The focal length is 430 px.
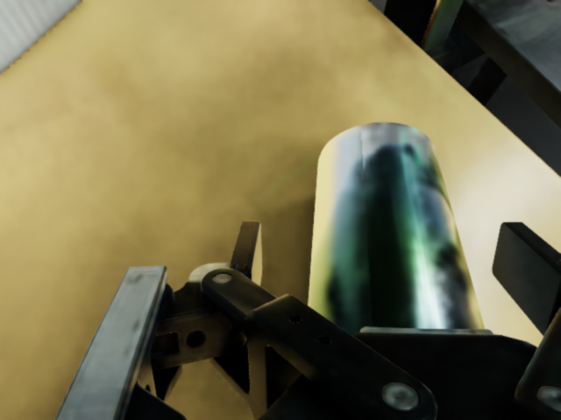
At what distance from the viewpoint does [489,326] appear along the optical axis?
18.5 centimetres

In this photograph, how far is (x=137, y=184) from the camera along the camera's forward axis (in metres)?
0.222

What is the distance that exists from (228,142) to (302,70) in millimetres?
64

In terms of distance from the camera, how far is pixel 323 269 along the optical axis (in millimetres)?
150

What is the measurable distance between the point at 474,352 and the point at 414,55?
207 mm

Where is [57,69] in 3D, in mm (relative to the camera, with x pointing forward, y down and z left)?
(258, -85, 135)

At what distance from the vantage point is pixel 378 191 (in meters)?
0.152

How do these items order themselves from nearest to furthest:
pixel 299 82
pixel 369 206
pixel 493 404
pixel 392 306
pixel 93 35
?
pixel 493 404
pixel 392 306
pixel 369 206
pixel 299 82
pixel 93 35

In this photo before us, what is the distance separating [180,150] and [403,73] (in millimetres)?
135

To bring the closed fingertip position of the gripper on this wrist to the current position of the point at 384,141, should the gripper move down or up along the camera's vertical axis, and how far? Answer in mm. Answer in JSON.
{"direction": "up", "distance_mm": 35}

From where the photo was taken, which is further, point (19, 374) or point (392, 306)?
point (19, 374)

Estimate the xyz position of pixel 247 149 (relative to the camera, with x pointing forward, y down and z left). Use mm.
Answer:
(228, -33, 18)

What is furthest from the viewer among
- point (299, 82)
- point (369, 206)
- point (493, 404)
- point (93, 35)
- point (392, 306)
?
point (93, 35)

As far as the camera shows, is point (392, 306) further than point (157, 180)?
No

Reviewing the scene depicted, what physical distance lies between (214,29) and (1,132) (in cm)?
13.8

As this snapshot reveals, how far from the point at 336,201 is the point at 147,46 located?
17.6cm

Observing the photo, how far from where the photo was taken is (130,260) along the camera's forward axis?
20.4cm

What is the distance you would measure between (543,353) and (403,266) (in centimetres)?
5.7

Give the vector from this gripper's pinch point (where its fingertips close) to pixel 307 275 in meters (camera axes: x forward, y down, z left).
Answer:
(0.028, 0.022, 0.024)

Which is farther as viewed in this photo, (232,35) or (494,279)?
(232,35)

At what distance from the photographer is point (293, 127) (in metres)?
0.233

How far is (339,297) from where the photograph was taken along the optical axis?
5.44 inches

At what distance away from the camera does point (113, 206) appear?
217 mm

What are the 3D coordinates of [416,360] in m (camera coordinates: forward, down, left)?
(0.087, 0.031, -0.028)

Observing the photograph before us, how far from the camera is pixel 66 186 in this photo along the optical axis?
0.731 feet

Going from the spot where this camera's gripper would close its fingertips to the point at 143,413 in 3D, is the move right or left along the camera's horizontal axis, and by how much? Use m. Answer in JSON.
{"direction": "left", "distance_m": 0.060}

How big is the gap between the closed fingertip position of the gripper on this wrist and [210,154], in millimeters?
102
